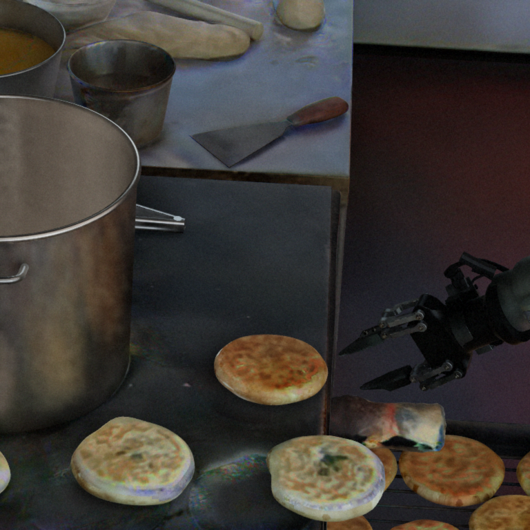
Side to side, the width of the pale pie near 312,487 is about 0.1m.
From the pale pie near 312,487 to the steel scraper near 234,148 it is 0.7m.
